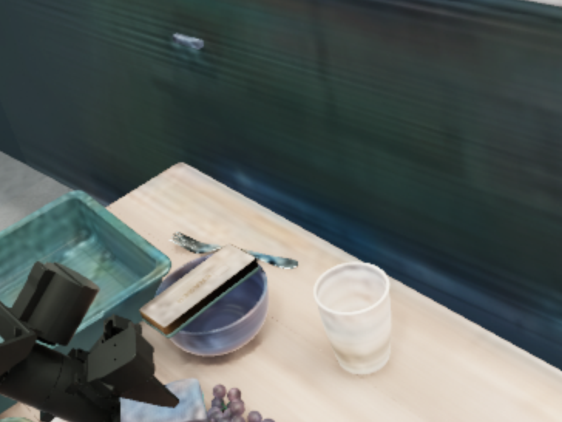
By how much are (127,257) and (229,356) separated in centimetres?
24.2

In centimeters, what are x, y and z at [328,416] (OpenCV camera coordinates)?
(5.2, 22.9, 102.0)

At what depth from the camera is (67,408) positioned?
0.855 metres

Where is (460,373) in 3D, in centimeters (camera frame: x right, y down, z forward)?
(20.3, 18.3, 103.5)

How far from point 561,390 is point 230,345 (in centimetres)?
37.5

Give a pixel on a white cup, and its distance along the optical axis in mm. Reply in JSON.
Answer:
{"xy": [365, 319], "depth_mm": 992}

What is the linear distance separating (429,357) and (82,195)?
1.892 feet

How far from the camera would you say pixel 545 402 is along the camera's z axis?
3.221 feet

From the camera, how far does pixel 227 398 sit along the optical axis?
40.77 inches

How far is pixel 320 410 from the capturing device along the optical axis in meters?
1.029

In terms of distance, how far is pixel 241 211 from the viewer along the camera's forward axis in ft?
4.458

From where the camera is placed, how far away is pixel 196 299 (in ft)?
3.540

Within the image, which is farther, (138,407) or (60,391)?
(138,407)

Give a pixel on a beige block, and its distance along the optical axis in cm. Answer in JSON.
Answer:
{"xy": [178, 297], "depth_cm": 108.7}

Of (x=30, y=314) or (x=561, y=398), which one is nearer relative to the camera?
(x=30, y=314)

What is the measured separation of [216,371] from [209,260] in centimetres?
13.7

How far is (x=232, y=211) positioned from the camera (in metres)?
1.363

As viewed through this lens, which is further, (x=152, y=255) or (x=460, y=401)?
(x=152, y=255)

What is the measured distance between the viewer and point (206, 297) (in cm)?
108.0
